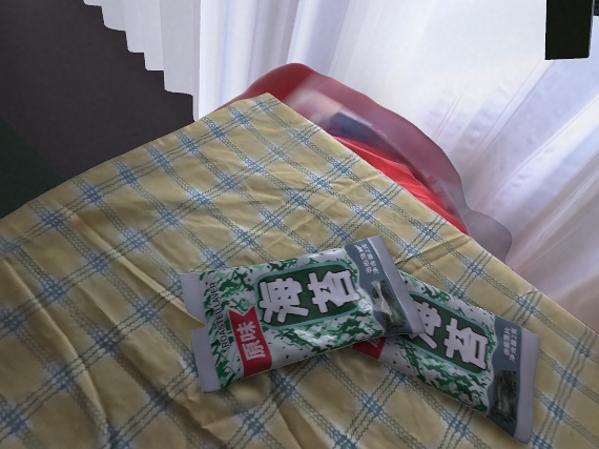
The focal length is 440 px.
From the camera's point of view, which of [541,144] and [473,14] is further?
[473,14]

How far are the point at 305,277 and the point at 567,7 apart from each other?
22.9 cm

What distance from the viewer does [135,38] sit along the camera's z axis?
4.288ft

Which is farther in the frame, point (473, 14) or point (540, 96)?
point (473, 14)

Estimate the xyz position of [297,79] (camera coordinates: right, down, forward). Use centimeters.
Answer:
(-0.3, -22.3, 67.9)

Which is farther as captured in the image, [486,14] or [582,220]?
[486,14]

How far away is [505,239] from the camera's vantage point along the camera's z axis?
1.816 feet

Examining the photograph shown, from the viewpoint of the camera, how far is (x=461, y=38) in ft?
1.723

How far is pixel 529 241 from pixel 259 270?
1.138 ft

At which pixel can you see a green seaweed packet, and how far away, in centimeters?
[244,301], 28.5 centimeters

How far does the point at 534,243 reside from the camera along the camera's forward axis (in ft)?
1.572

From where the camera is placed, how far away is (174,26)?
1.115 m

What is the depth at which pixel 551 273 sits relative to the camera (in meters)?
0.457

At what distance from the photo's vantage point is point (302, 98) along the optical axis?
66.3 centimetres

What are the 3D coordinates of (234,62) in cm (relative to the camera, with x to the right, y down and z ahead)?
(-14.1, -35.1, 95.6)

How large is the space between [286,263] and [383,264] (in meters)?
0.071

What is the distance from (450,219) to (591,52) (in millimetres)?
220

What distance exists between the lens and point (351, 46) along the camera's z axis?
2.191 feet
